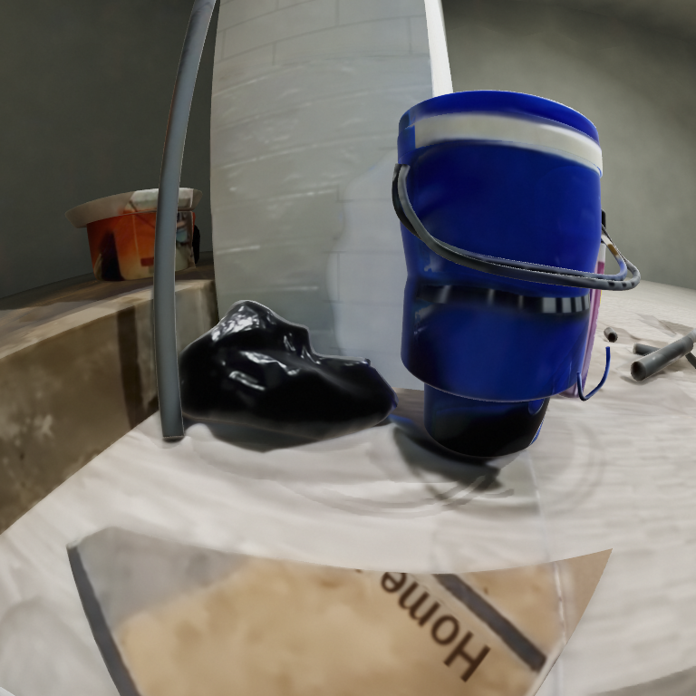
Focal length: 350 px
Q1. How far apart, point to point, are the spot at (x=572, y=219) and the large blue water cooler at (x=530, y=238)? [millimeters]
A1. about 50 millimetres

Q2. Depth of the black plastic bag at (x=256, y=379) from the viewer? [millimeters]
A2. about 383 millimetres

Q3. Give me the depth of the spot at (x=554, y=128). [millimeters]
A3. about 213 millimetres

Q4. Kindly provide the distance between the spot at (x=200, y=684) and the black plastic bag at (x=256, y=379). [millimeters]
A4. about 310 millimetres

